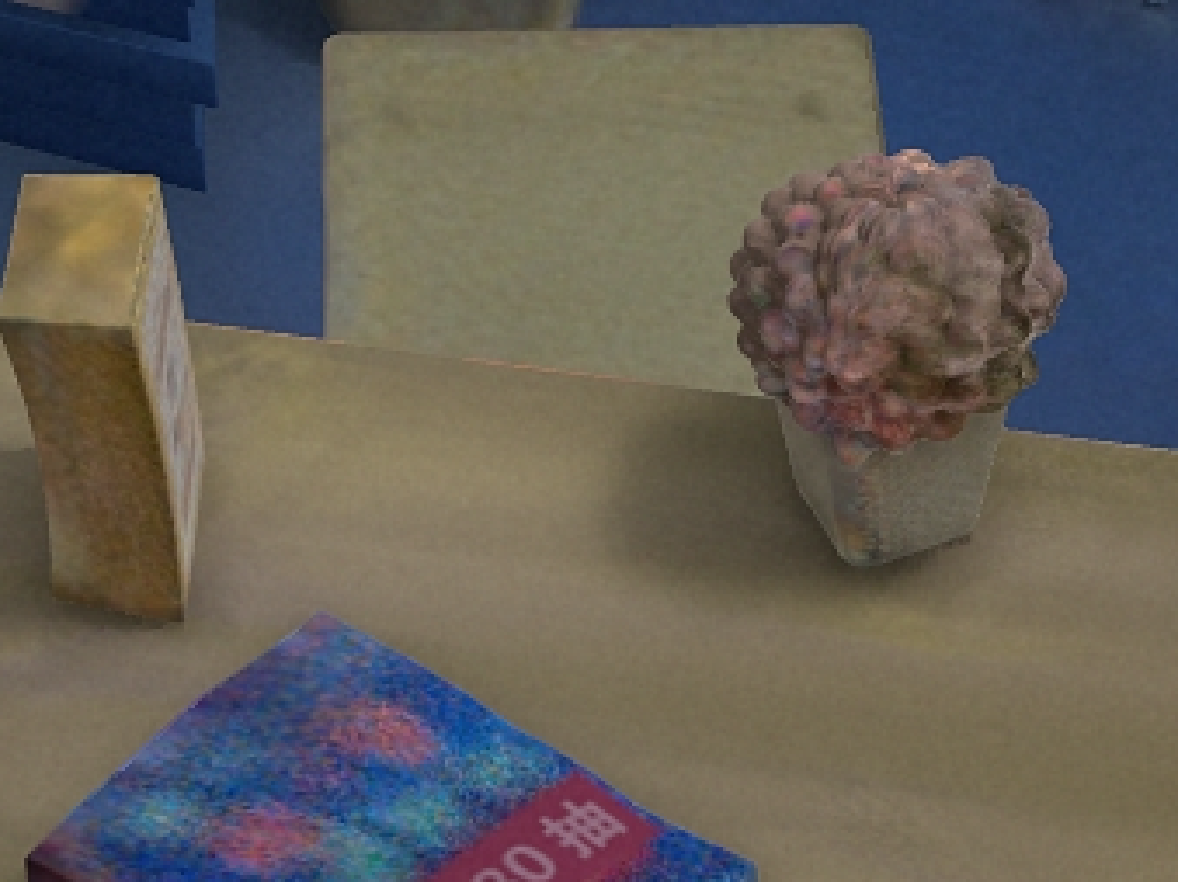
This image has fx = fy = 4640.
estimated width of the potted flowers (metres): 0.12
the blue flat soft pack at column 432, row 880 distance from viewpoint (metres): 1.76
